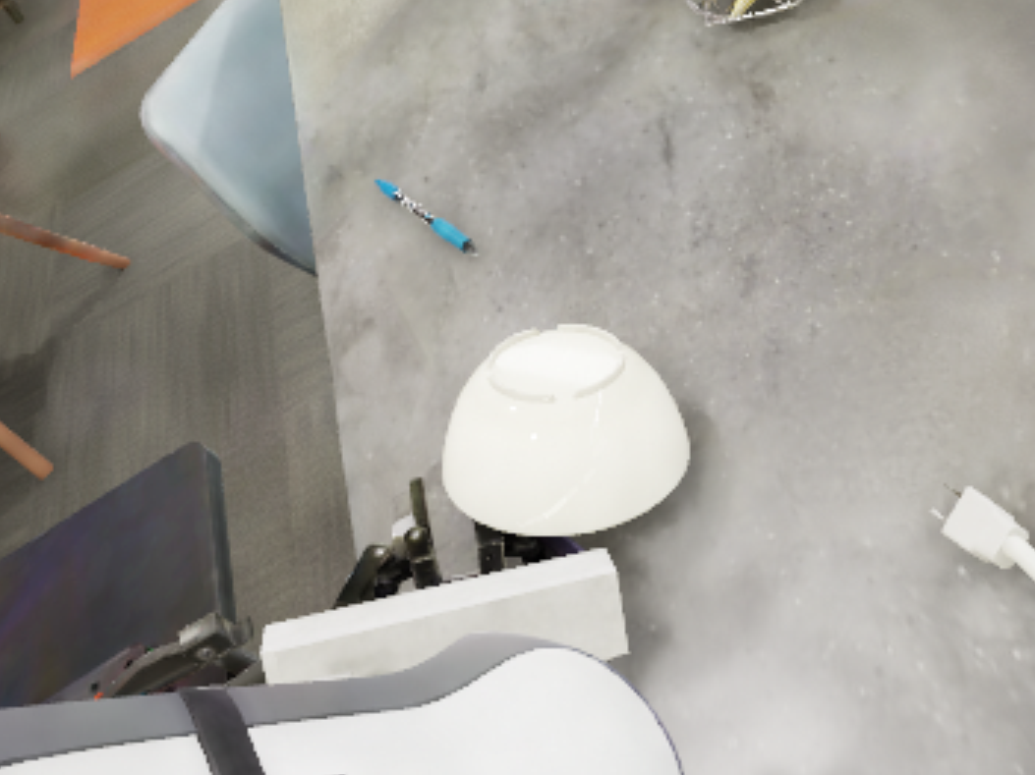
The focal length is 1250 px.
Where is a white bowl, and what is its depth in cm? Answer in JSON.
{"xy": [546, 411], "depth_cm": 60.8}
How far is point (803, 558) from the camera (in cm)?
60.5
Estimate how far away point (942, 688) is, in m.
0.537
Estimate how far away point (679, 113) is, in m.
0.862
